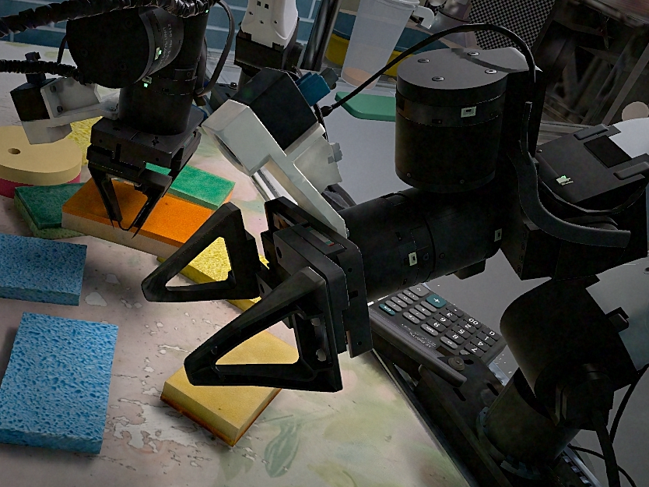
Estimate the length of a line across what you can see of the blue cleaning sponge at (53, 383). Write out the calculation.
Actual span ≈ 7.4 cm
Opposite edges: (4, 376), (108, 391)
Apparent span = √((108 − 4)² + (391 − 376)²) = 105 px
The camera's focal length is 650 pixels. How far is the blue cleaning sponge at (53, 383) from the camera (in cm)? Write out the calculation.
Distance from the camera = focal length × actual span ÷ apparent span = 650 × 7.4 ÷ 105 = 45.8 cm
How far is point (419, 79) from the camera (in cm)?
32.9
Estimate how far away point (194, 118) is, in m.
0.549
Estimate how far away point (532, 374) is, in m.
0.450
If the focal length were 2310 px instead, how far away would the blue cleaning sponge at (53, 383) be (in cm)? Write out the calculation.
Distance from the camera = focal length × actual span ÷ apparent span = 2310 × 7.4 ÷ 105 = 162.8 cm
